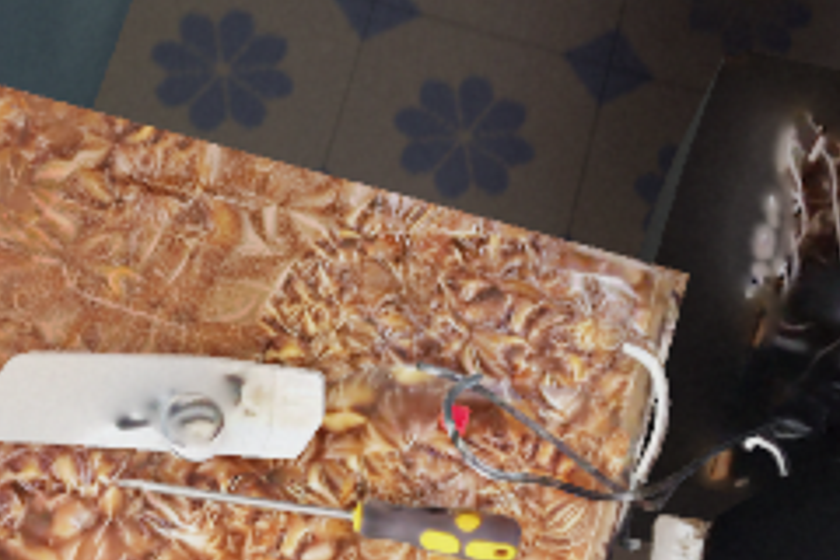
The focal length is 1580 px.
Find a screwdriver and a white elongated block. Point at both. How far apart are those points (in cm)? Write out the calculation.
Screwdriver: pixel (446, 526), depth: about 96.3 cm
White elongated block: pixel (96, 411), depth: about 96.4 cm
Gap in the image plane: about 22.5 cm
Depth gap = 96.4 - 96.3 = 0.1 cm
Straight-line distance = sqrt(gap in the image plane^2 + depth gap^2) = sqrt(22.5^2 + 0.1^2) = 22.5 cm
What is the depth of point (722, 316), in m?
1.590
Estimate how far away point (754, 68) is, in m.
1.639
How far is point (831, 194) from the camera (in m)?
1.656
